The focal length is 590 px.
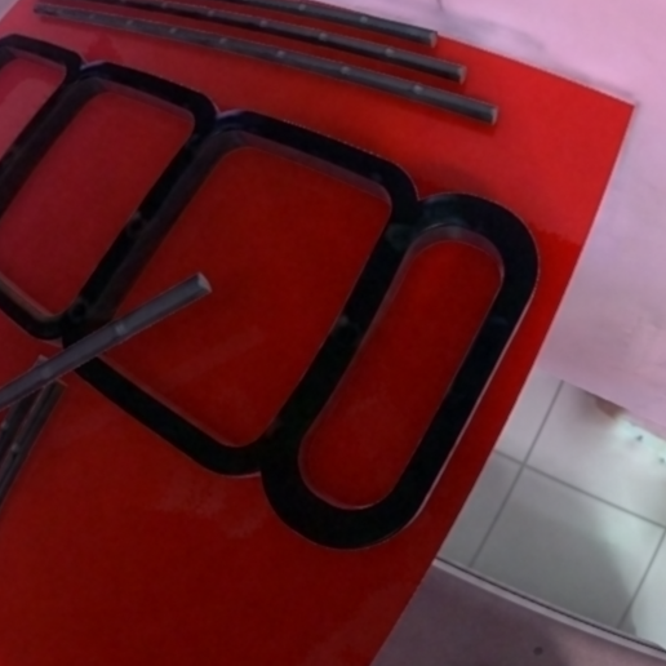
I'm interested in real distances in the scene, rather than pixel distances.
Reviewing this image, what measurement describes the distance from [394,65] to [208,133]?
126 mm

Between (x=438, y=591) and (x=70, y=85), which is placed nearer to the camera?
(x=70, y=85)

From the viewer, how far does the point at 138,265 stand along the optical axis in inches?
13.00

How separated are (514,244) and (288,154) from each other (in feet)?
0.463

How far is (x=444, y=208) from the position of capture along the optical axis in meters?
0.286

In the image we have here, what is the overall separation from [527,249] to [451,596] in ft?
1.849

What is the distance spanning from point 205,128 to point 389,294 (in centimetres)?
15.2

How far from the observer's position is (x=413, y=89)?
0.327 metres

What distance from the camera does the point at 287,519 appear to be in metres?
0.259

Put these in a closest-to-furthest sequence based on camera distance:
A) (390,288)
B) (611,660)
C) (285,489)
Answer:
(285,489) → (390,288) → (611,660)

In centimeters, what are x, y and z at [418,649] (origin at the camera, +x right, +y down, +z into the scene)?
(10.3, 40.8, 67.5)

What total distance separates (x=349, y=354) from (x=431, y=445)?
2.26 inches

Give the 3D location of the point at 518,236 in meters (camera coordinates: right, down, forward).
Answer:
(0.090, -0.046, 0.274)

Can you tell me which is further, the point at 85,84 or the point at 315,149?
the point at 85,84

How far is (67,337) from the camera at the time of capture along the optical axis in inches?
12.10

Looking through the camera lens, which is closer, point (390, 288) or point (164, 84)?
point (390, 288)

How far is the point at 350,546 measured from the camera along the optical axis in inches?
9.85

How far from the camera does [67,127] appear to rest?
390mm

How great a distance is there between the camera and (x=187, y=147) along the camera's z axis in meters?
0.329

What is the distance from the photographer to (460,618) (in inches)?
26.62

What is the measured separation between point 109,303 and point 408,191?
0.591 ft

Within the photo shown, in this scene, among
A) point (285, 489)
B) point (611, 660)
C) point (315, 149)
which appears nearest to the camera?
point (285, 489)

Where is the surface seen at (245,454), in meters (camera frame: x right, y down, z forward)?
(-0.041, 0.057, 0.270)
